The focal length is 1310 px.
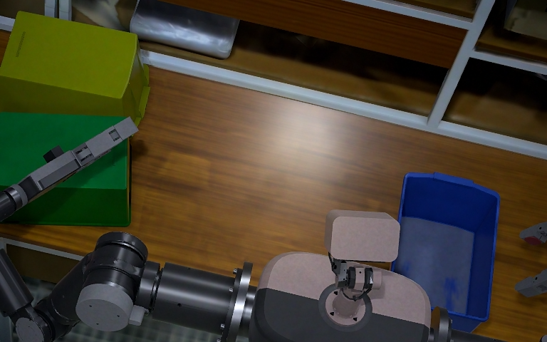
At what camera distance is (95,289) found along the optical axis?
2198mm

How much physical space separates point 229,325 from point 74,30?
1.034 meters

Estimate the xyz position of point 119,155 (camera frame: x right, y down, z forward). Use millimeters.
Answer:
(-332, -33, 2821)

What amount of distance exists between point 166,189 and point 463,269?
0.693 metres

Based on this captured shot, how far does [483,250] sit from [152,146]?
2.578 ft

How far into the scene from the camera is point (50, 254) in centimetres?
290.1

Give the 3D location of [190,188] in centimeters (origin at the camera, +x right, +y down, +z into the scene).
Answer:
(-18.8, 3.9, 296.7)

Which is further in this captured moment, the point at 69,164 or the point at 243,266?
the point at 69,164

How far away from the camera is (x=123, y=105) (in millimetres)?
2923

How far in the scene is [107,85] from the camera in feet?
9.551

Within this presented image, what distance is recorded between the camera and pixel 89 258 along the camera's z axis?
2.330 m

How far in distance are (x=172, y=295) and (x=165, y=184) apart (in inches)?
30.17

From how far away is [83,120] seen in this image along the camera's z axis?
285.5cm

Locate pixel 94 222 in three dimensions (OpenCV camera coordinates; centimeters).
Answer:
(-39.3, 11.3, 287.5)

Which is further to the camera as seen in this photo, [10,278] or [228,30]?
[228,30]

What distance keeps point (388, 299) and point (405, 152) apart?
0.935 m

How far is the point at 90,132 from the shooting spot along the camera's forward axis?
2.842 meters

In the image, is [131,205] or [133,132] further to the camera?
[131,205]

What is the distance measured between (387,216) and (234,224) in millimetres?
893

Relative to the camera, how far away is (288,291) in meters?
2.192

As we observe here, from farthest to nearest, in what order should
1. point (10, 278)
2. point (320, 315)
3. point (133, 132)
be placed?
1. point (133, 132)
2. point (10, 278)
3. point (320, 315)

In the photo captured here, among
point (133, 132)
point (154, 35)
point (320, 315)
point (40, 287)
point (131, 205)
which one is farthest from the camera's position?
point (40, 287)

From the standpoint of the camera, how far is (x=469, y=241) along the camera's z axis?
299.3 centimetres
